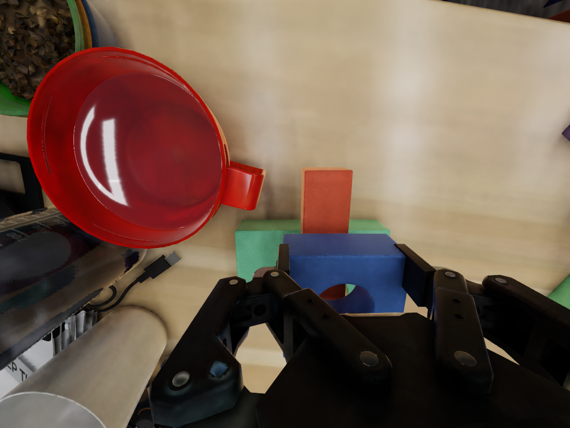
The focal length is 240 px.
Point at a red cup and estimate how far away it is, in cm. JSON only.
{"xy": [91, 121], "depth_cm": 19.5}
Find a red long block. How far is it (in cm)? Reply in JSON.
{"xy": [329, 205], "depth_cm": 18.8}
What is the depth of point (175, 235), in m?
0.20
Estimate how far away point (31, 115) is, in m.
0.16
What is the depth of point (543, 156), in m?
0.25
